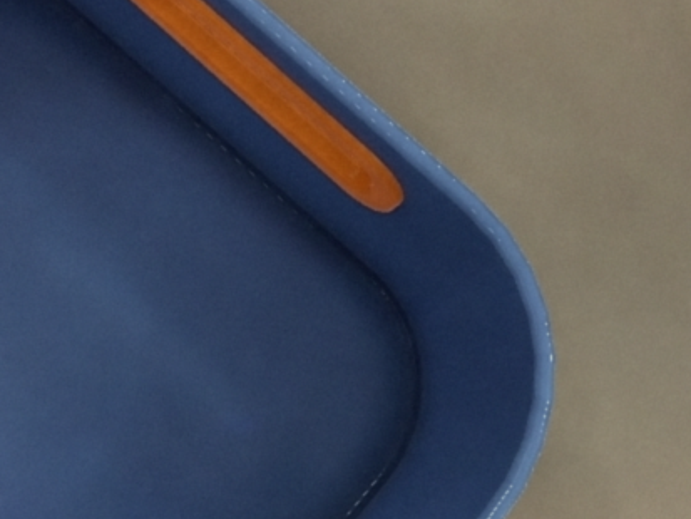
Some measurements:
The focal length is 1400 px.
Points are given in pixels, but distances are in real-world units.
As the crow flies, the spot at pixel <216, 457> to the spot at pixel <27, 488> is 4 cm.
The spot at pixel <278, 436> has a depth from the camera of 34 cm.
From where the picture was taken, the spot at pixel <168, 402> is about 34 cm away.
